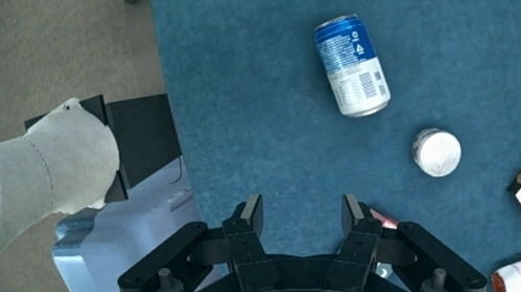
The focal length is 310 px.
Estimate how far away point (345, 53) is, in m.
0.330
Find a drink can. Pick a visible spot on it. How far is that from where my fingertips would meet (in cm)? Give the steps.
Where the fingertips would meet: at (302, 211), depth ≈ 18.9 cm
Drink can: at (345, 70), depth ≈ 33.7 cm
Forward = object depth − fingertip depth = 33.7 − 18.9 = 14.8 cm
Right of the fingertips ≈ 4.8 cm
Down from the fingertips ≈ -12.6 cm
Straight-line distance = √(forward² + right² + down²) = √(14.8² + 4.8² + (-12.6)²) = 20.0 cm
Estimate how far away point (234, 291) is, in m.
0.097
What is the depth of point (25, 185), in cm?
25.0
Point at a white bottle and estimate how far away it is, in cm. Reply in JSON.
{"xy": [506, 289], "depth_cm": 41.1}
